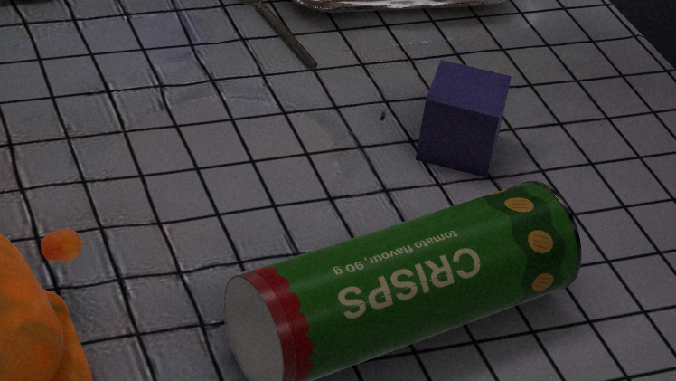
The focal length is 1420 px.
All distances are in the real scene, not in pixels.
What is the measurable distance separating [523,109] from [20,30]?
1.232ft

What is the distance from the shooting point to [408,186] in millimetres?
957

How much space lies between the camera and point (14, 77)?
100.6 cm

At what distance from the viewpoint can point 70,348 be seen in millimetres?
771

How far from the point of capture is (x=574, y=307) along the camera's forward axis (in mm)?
882

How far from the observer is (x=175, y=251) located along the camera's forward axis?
88.2 cm

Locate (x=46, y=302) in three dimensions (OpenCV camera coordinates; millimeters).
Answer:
(-157, 60, 767)

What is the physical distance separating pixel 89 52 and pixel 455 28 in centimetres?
28.5

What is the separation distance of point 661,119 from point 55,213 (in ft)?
1.48

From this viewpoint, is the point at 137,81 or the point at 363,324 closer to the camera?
the point at 363,324

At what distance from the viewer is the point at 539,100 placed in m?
1.05

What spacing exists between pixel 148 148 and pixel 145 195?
0.05 meters

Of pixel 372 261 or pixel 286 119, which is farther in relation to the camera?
pixel 286 119

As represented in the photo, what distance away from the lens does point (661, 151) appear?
1.02m

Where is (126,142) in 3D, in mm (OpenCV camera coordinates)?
(-143, -32, 962)

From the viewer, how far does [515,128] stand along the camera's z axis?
3.354 feet

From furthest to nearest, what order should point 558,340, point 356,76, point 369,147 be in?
point 356,76 > point 369,147 > point 558,340
